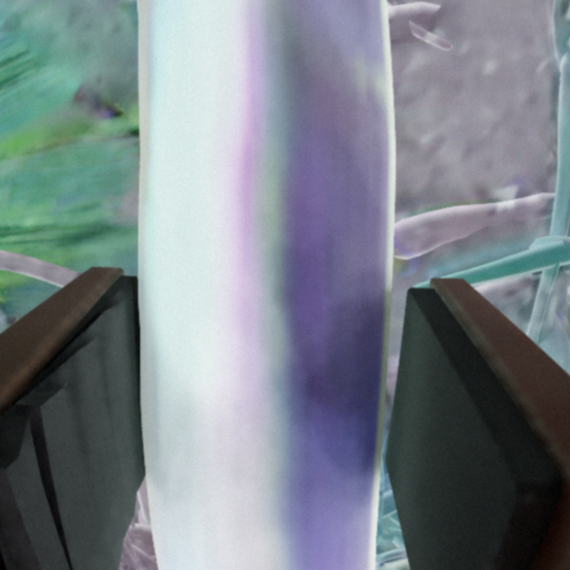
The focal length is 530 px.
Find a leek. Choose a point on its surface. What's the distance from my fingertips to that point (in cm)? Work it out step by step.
Where the fingertips would meet: pixel (273, 377), depth ≈ 6.5 cm
Leek: pixel (313, 91), depth ≈ 4.9 cm
Ahead = object depth − fingertip depth = 4.9 − 6.5 = -1.6 cm
Right of the fingertips ≈ 0.4 cm
Down from the fingertips ≈ -3.0 cm
Straight-line distance = √(ahead² + right² + down²) = √((-1.6)² + 0.4² + (-3.0)²) = 3.4 cm
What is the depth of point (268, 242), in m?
0.050
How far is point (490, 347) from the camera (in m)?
0.043
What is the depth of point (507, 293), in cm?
36.5
